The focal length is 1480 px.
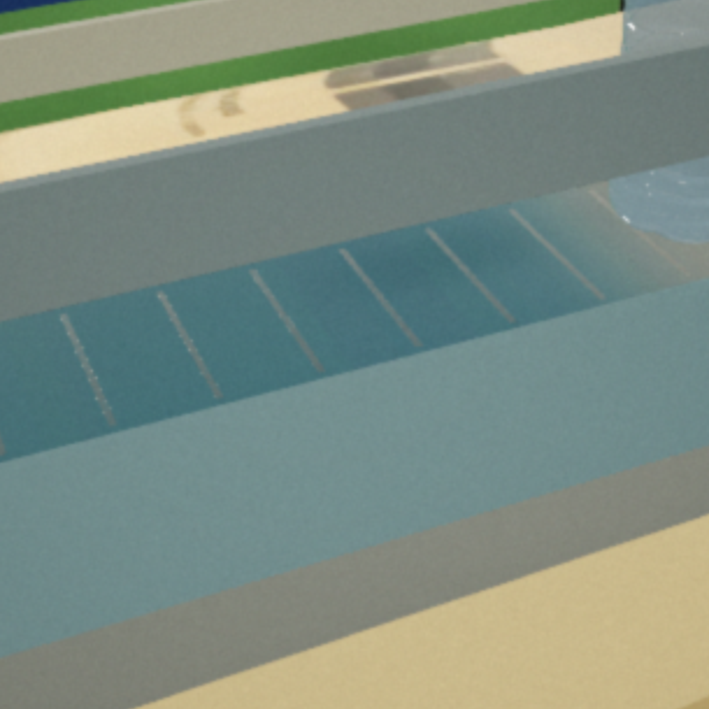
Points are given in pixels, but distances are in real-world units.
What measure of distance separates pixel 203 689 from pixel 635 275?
0.229 meters

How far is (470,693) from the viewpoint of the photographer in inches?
18.73

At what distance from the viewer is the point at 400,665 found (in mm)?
486

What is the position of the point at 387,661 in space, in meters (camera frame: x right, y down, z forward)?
(0.011, 0.100, 0.488)

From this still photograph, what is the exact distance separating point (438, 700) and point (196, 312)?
17.5 centimetres

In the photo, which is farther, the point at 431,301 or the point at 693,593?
the point at 431,301

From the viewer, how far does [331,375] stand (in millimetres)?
523

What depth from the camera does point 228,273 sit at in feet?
1.908

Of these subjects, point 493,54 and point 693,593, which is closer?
point 693,593

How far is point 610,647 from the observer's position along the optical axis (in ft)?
1.610

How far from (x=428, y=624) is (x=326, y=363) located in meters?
0.098

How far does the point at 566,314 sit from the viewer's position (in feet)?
1.808

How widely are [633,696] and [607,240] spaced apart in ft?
0.644

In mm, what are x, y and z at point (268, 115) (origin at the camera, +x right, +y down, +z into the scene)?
(-67, -186, 1147)

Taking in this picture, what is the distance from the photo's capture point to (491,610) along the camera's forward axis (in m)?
0.506

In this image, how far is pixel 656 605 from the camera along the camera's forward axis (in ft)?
1.660

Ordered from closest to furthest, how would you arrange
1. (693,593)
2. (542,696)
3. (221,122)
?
(542,696) → (693,593) → (221,122)

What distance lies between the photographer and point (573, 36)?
49.48 inches

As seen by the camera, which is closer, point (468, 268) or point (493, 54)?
point (468, 268)

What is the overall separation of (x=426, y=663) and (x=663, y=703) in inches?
2.99

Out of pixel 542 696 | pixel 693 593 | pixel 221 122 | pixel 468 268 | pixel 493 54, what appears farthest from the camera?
pixel 493 54

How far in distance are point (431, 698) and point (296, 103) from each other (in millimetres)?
757

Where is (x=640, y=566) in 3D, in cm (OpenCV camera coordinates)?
(10.0, 7.4, 52.2)
